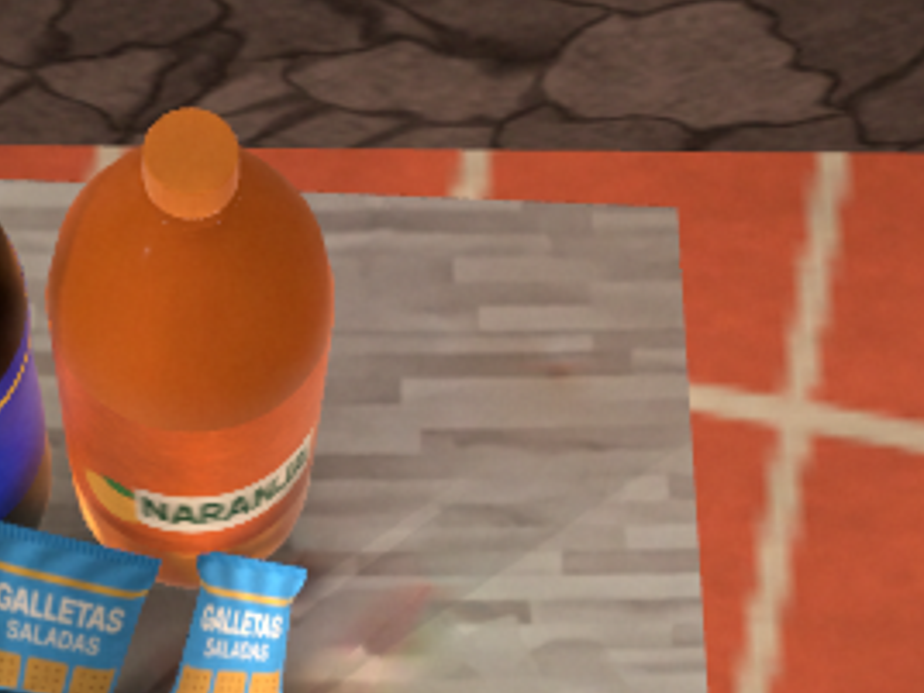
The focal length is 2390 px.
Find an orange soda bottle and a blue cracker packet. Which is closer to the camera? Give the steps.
Orange soda bottle: at (170, 446), depth ≈ 85.6 cm
Blue cracker packet: at (32, 594), depth ≈ 97.4 cm
Compare the depths: 85.6 < 97.4
Closer to the camera: orange soda bottle
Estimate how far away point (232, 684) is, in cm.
101.7
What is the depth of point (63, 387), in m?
0.878
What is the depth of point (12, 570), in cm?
96.7
